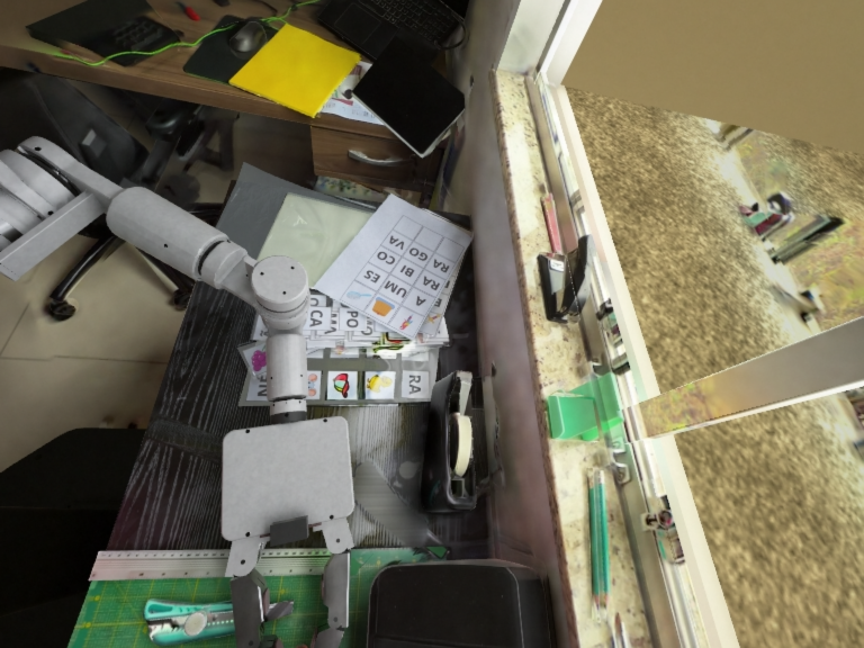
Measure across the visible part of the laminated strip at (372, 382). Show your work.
Real size ≈ 8.9 cm
Opposite edges: (372, 404), (373, 354)
Size in the image = √((373 - 372)² + (404 - 354)²) = 50 px
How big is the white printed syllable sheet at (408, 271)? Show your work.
Real size ≈ 20.9 cm
Opposite edges: (353, 239), (442, 291)
Size in the image = √((442 - 353)² + (291 - 239)²) = 103 px
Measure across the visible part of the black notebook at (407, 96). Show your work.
Real size ≈ 26.9 cm
Opposite edges: (371, 65), (448, 130)
Size in the image = √((448 - 371)² + (130 - 65)²) = 101 px
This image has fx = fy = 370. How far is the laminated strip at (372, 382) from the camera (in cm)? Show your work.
Distance from the camera = focal length × real size / size in the image = 370 × 8.9 / 50 = 65.9 cm
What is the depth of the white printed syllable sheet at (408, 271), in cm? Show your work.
Distance from the camera = focal length × real size / size in the image = 370 × 20.9 / 103 = 75.1 cm
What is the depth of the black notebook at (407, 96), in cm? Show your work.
Distance from the camera = focal length × real size / size in the image = 370 × 26.9 / 101 = 98.5 cm
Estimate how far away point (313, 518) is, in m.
0.46
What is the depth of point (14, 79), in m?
1.04
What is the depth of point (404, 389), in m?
0.64
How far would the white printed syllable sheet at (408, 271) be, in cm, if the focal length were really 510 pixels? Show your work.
Distance from the camera = focal length × real size / size in the image = 510 × 20.9 / 103 = 103.5 cm
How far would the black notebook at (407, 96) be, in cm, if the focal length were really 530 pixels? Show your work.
Distance from the camera = focal length × real size / size in the image = 530 × 26.9 / 101 = 141.2 cm
